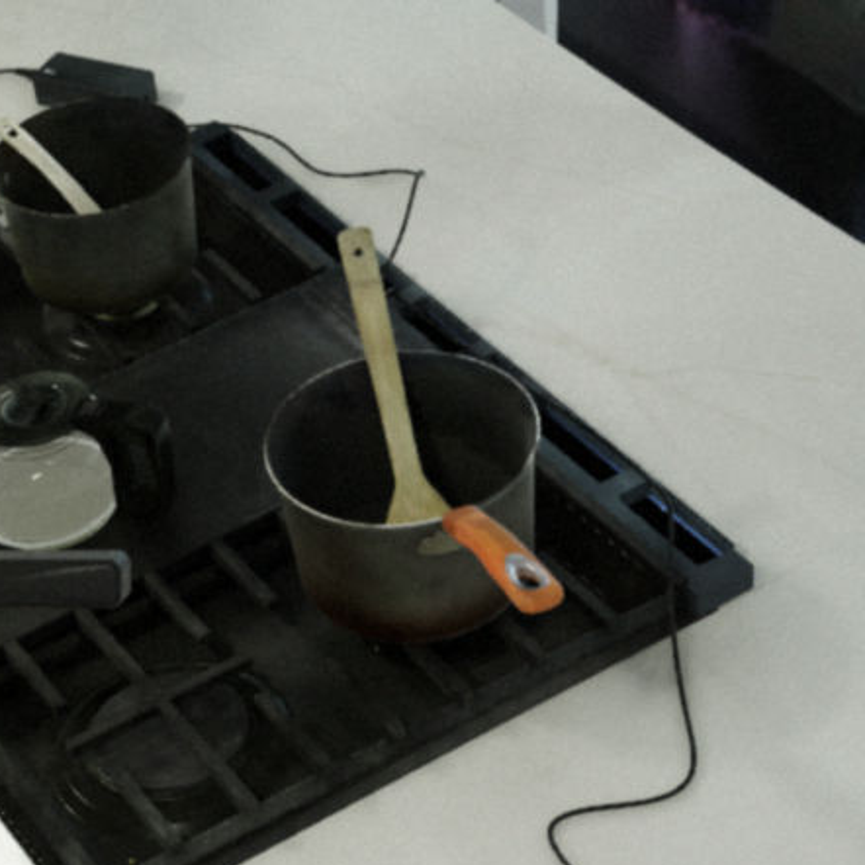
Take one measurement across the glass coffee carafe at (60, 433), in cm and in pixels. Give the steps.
True span ≈ 13.2 cm
Edges: (51, 371), (77, 543)
Apparent span = √((77 - 51)² + (543 - 371)²) = 174 px
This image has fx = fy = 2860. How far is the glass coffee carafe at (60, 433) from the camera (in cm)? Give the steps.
Depth = focal length · true span / apparent span = 2860 · 13.2 / 174 = 217.0 cm
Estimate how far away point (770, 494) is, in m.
2.135
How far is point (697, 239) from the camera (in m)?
2.385
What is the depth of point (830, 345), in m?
2.255
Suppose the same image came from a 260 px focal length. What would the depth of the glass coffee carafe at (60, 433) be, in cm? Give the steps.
Depth = focal length · true span / apparent span = 260 · 13.2 / 174 = 19.7 cm
